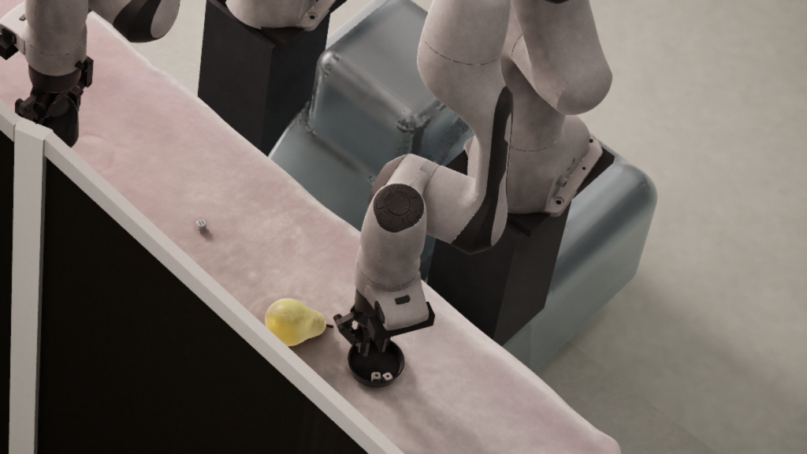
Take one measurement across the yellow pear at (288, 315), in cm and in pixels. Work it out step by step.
Actual size ≈ 7.6 cm
Opposite edges: (274, 302), (312, 337)
Size in the image = √((312 − 274)² + (337 − 302)²) = 52 px
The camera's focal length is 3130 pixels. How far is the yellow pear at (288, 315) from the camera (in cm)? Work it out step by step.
Depth = focal length × actual size ÷ size in the image = 3130 × 7.6 ÷ 52 = 457.5 cm
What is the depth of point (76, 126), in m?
4.559
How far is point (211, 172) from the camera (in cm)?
469.4
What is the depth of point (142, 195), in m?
4.656
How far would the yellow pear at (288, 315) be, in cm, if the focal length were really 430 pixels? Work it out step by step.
Depth = focal length × actual size ÷ size in the image = 430 × 7.6 ÷ 52 = 62.8 cm
